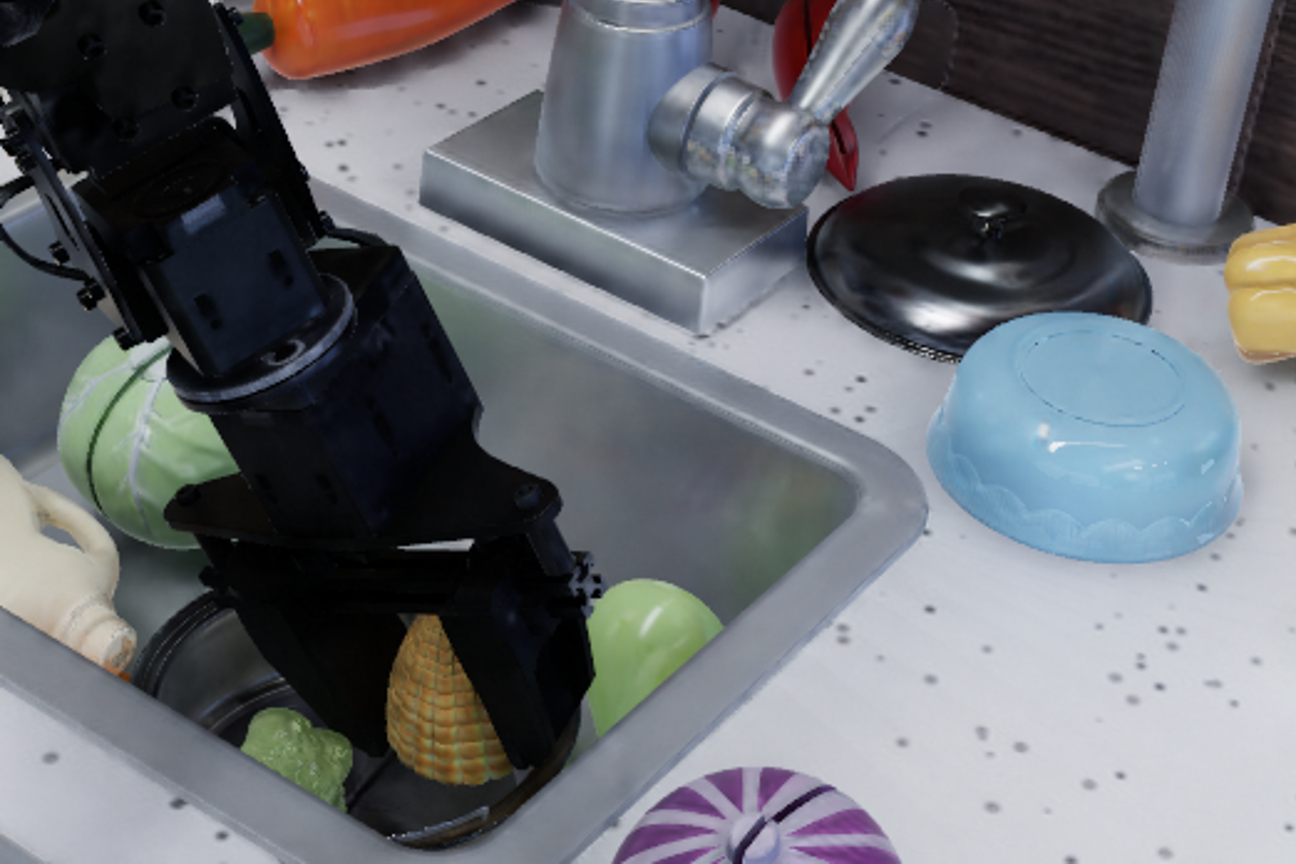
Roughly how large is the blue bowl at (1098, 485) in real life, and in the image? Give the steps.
Actual size ≈ 7.4 cm
Edges: (926, 438), (1240, 438)
Size in the image = 1240 - 926 = 314 px
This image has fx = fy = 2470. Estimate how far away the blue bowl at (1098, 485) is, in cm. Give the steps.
Depth = focal length · actual size / size in the image = 2470 · 7.4 / 314 = 58.2 cm
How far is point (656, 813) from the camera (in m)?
0.430
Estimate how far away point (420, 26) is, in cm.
71.9
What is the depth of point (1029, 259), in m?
0.652
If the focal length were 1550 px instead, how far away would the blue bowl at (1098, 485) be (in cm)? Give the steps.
Depth = focal length · actual size / size in the image = 1550 · 7.4 / 314 = 36.5 cm
